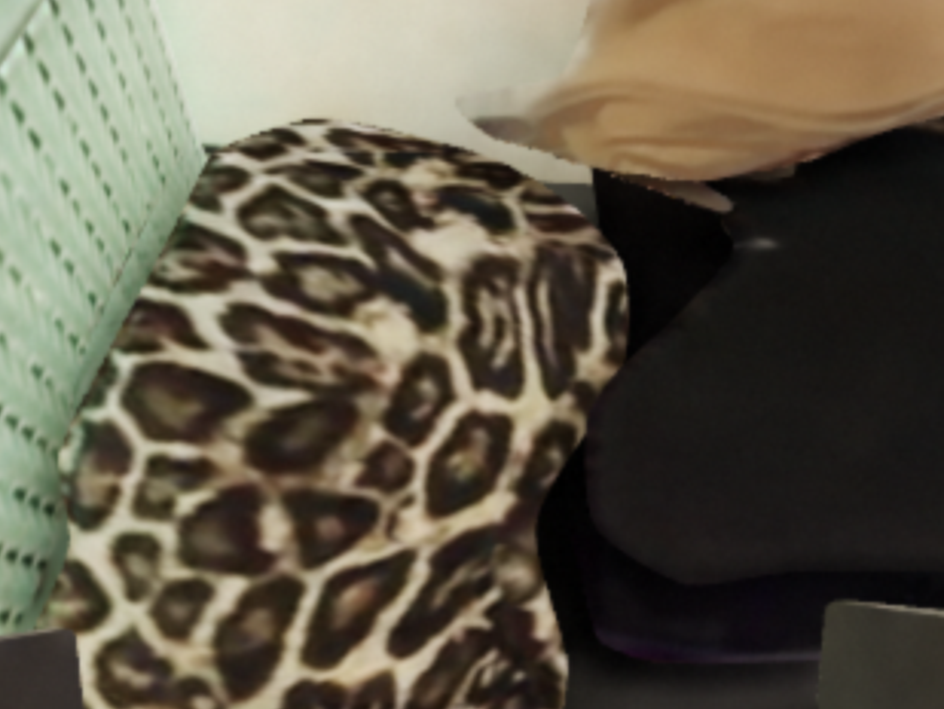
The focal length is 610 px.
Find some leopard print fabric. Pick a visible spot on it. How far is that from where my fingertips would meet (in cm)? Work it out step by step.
Where the fingertips would meet: at (451, 669), depth ≈ 7.3 cm
Leopard print fabric: at (215, 582), depth ≈ 16.4 cm
Ahead = object depth - fingertip depth = 16.4 - 7.3 = 9.1 cm
Right of the fingertips ≈ -6.8 cm
Down from the fingertips ≈ 1.5 cm
Distance = sqrt(ahead^2 + right^2 + down^2) = sqrt(9.1^2 + (-6.8)^2 + 1.5^2) = 11.5 cm
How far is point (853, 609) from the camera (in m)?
0.07
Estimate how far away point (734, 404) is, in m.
0.15
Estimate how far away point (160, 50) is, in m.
0.23
